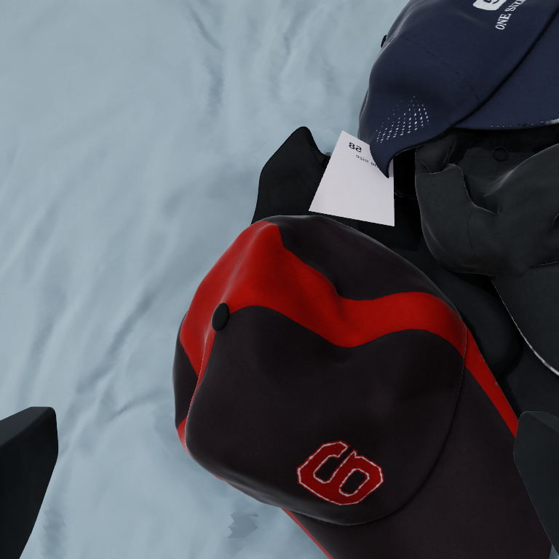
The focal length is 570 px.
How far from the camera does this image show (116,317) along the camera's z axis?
51.5 cm

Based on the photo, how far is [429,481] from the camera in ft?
0.992

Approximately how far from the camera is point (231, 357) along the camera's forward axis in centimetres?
29.6

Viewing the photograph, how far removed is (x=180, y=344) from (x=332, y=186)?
14.5 cm

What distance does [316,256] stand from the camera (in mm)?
348

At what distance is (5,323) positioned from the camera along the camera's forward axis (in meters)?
0.561

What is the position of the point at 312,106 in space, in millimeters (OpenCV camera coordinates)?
(30, -159, 522)

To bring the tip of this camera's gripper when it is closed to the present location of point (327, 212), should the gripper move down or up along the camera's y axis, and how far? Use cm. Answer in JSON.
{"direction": "up", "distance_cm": 7.2}

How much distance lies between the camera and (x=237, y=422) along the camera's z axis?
0.289 metres

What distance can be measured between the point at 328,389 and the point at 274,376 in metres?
0.028

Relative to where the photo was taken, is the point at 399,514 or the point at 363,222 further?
the point at 363,222

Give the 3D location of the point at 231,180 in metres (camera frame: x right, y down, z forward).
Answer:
(-0.044, -0.091, 0.524)

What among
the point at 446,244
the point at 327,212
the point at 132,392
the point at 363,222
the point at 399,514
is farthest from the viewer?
the point at 132,392

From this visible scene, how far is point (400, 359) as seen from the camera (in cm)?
29.5

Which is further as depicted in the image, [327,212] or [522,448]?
[327,212]

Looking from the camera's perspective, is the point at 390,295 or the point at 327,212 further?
the point at 327,212

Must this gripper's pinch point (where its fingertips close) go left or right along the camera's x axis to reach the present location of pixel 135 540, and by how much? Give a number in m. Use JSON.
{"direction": "left", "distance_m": 0.106}

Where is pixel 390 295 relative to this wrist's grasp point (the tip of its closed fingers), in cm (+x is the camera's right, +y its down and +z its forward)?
(6.1, -2.0, 21.7)

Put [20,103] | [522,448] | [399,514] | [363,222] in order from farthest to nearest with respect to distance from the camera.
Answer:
[20,103] → [363,222] → [399,514] → [522,448]

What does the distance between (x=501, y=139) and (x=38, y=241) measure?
451 mm

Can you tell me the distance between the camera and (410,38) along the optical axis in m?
0.367

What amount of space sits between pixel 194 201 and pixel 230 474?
287 mm

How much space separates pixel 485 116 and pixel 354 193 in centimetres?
9.1

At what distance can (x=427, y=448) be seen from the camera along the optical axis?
0.303m

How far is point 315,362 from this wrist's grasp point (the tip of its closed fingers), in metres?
0.189

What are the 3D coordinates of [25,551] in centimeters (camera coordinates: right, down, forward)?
(-19.6, 20.9, 43.8)

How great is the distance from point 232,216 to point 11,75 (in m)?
0.415
